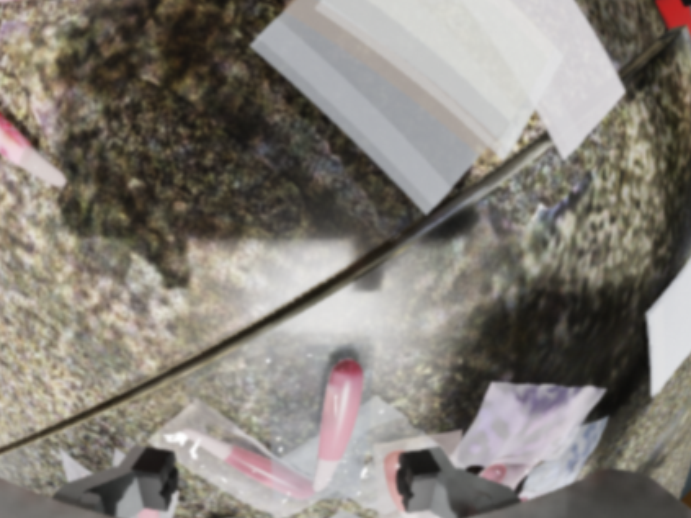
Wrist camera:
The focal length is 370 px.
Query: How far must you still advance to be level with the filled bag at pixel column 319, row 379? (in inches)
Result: about 2.6 in
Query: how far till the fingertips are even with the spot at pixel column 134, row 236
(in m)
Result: about 0.072 m
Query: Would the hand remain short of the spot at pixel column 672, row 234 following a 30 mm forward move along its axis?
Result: yes
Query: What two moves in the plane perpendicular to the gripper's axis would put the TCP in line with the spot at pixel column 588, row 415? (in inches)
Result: 9.7 in right / 3.0 in down
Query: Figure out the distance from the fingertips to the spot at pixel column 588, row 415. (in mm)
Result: about 278 mm
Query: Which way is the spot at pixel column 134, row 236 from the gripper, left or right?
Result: left
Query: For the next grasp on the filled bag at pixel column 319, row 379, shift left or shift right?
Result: right
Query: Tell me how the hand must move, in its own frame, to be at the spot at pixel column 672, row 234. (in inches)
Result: 11.6 in right / 2.9 in up / 2.7 in forward
